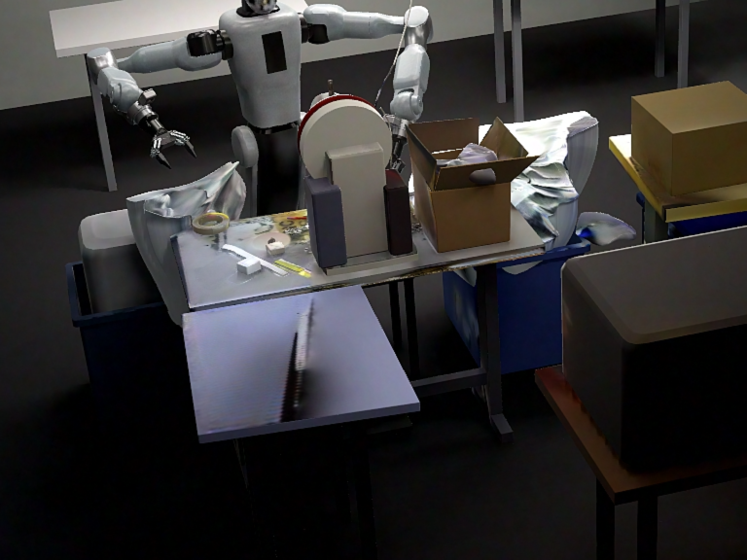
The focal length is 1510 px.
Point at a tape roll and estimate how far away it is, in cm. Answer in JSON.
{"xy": [212, 229], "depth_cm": 466.2}
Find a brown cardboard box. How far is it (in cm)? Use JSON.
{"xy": [461, 209], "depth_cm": 438.7}
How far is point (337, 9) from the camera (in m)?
5.04
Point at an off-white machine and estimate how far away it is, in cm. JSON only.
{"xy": [337, 202], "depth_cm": 427.6}
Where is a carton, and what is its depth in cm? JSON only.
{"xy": [680, 157], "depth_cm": 460.5}
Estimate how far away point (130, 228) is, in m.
4.92
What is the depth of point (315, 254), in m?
4.39
